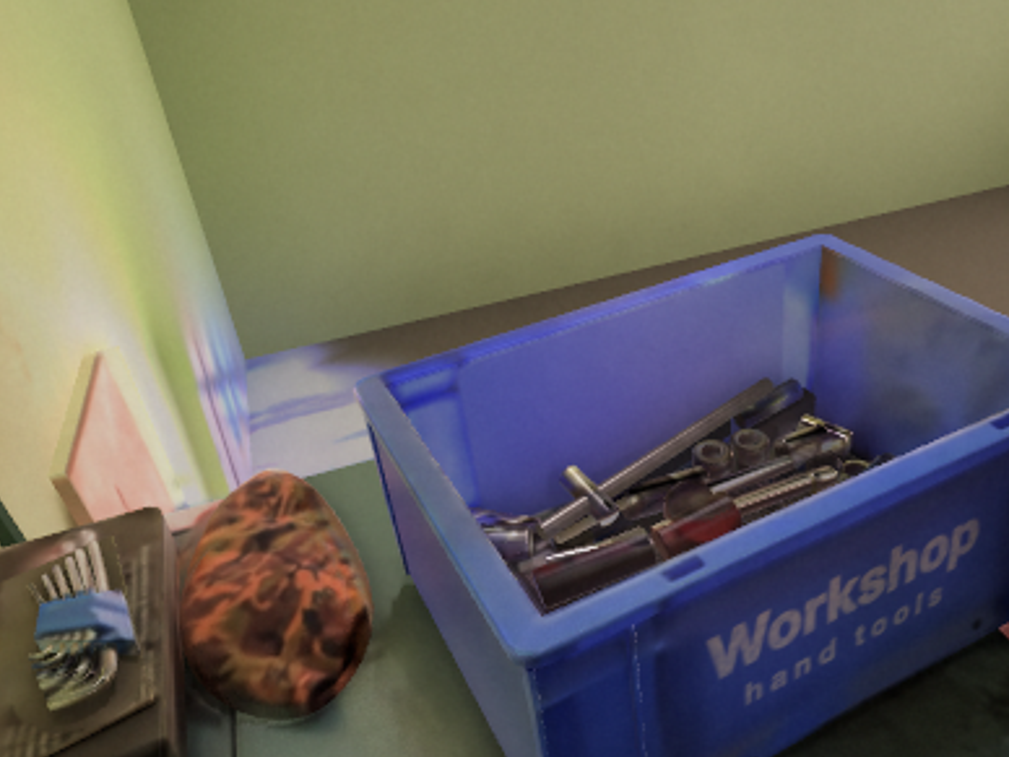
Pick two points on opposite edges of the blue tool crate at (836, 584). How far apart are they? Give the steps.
Physical size ≈ 29.6 cm
Opposite edges: (665, 283), (881, 694)
Size in the image = sqrt((881 - 665)^2 + (694 - 283)^2) = 464 px
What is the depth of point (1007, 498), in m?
0.51
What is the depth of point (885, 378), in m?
0.67
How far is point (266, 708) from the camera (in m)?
0.56
